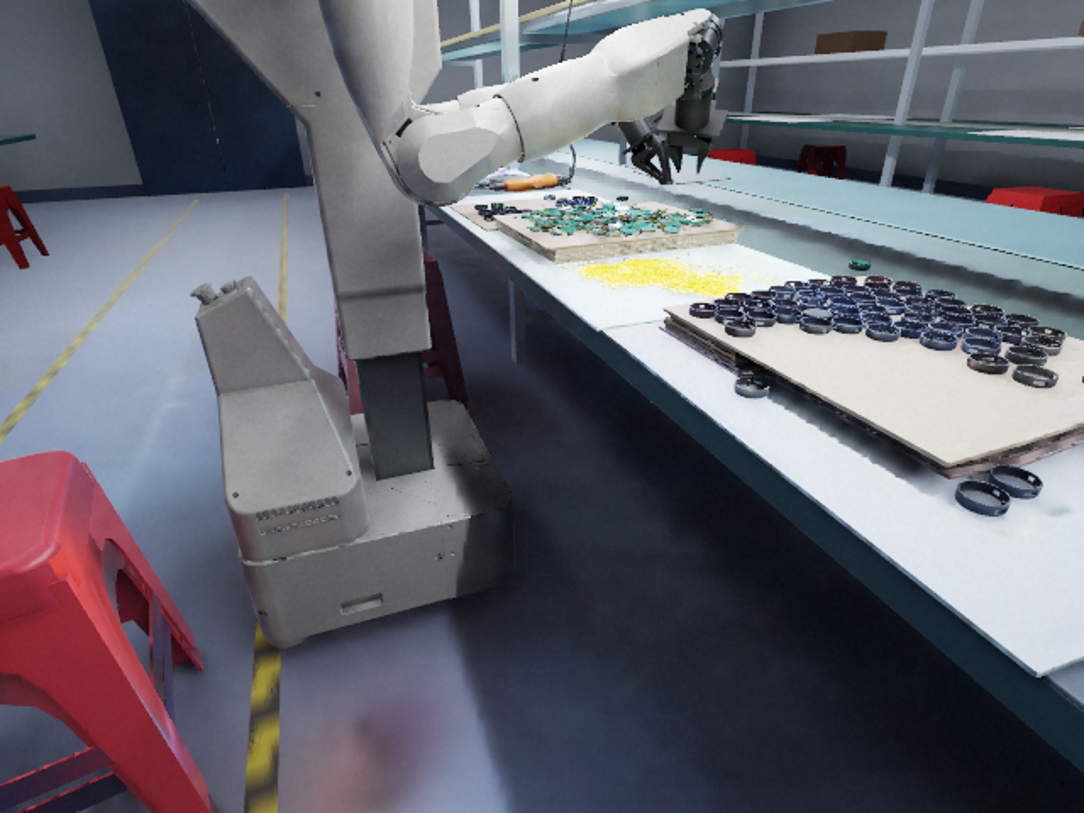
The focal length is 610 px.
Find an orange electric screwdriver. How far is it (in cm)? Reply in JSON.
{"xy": [551, 180], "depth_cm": 166.7}
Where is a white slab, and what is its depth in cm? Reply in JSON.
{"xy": [1020, 576], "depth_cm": 34.5}
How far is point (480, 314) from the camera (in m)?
2.921
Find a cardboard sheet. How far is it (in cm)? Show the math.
Location: (590, 243)
Edges: (511, 238), (731, 243)
Apparent size = √((731 − 511)² + (243 − 238)²) = 220 px
Physical size ≈ 38.0 cm
Depth = focal length × physical size ÷ apparent size = 610 × 38.0 ÷ 220 = 105.4 cm
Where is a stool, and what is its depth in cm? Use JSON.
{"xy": [49, 549], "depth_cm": 68.3}
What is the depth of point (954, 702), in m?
1.063
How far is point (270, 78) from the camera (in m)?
0.879
